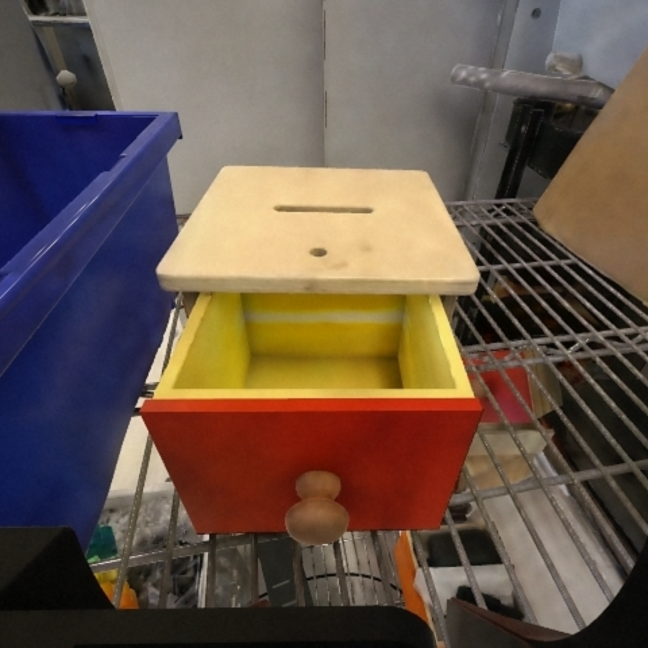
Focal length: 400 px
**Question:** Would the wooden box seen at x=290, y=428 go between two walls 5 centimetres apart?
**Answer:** no

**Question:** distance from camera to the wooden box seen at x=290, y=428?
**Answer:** 14.1 centimetres

